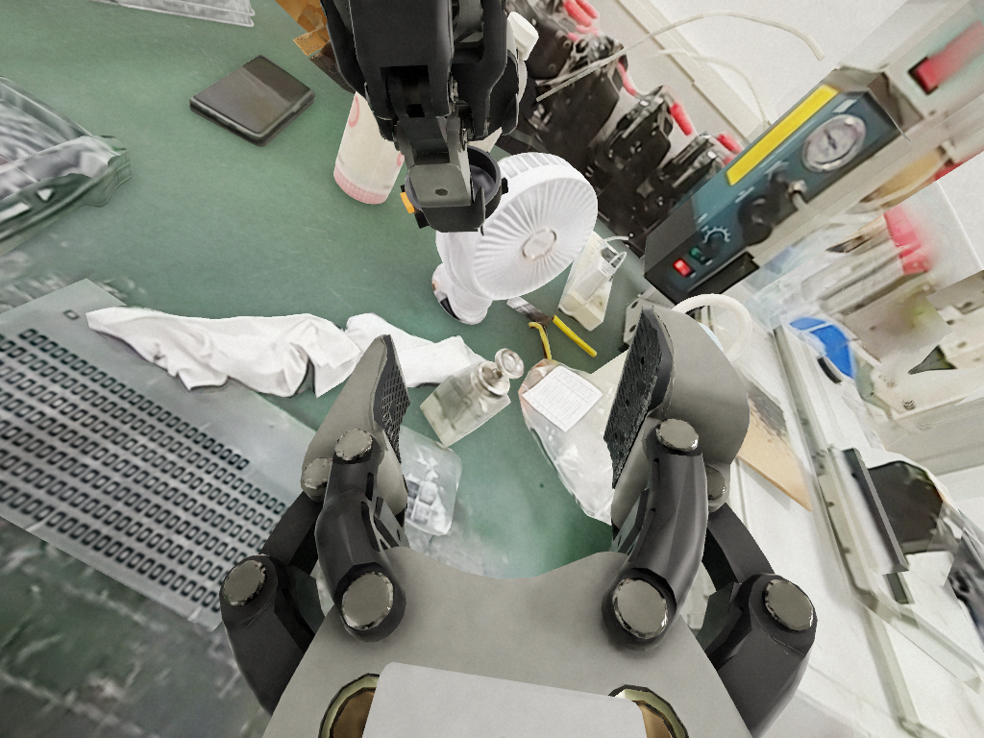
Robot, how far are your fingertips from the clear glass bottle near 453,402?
~212 mm.

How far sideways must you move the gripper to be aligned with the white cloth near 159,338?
Left: 243 mm.

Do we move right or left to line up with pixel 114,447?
Left.

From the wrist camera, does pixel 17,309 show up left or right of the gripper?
Left.

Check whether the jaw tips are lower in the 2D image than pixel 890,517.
No.

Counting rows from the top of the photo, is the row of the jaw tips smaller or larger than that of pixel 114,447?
Smaller.

